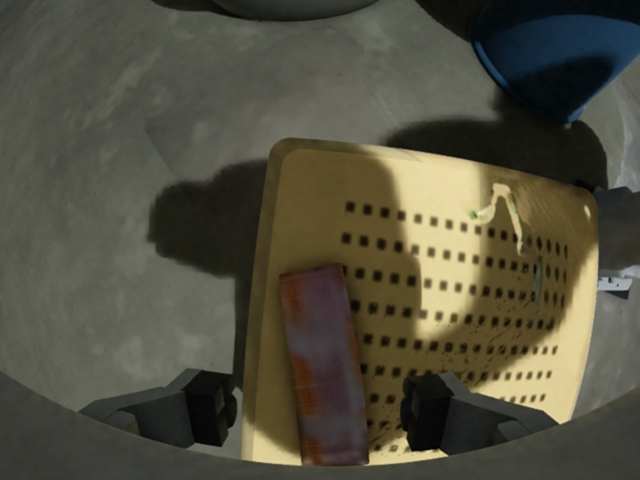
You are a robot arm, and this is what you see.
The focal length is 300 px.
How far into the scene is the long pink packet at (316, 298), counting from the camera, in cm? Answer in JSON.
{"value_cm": 16.8}
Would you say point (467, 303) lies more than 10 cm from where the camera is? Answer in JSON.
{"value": true}
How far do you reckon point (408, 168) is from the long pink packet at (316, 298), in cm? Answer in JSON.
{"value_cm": 10.0}
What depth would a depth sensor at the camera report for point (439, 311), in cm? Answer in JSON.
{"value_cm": 17.3}
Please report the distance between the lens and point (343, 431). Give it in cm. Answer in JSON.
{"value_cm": 15.8}
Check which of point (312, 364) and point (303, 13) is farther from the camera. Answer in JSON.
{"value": "point (303, 13)"}
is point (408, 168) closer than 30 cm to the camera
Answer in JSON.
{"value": true}
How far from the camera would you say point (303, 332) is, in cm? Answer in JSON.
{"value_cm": 16.6}
